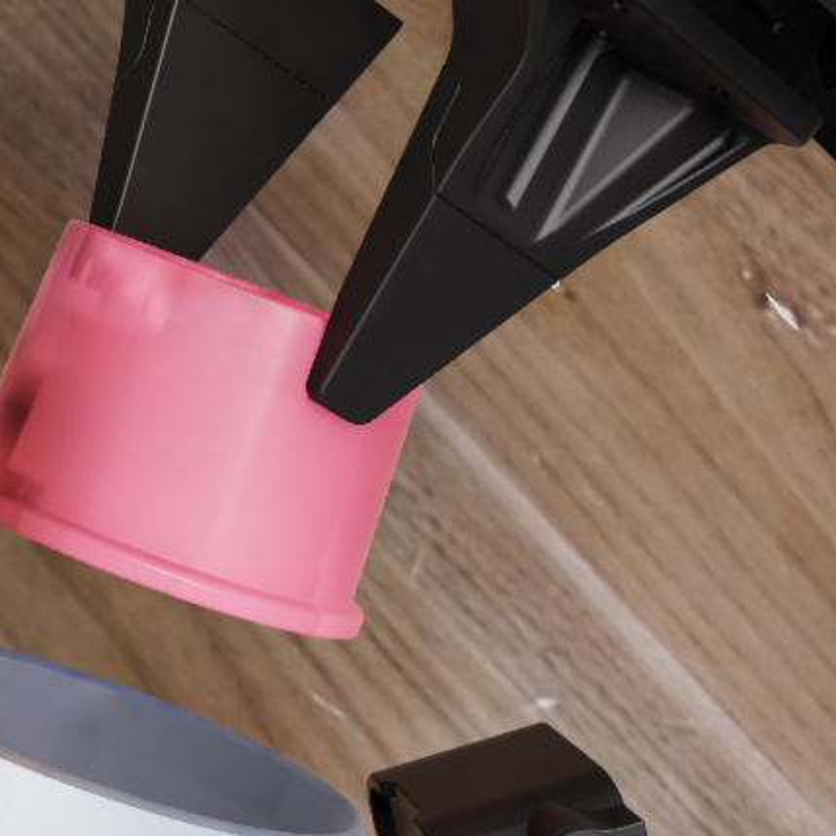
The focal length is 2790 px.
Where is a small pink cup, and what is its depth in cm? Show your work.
Location: (269, 523)
Edges: (6, 362), (383, 504)
Size in the image = √((383 - 6)² + (504 - 362)²) = 403 px
Actual size ≈ 6.0 cm
Distance from the camera = focal length × actual size / size in the image = 2790 × 6.0 / 403 = 41.5 cm
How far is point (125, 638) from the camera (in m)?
0.600
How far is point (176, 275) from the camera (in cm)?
39.7
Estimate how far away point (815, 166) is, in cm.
63.8
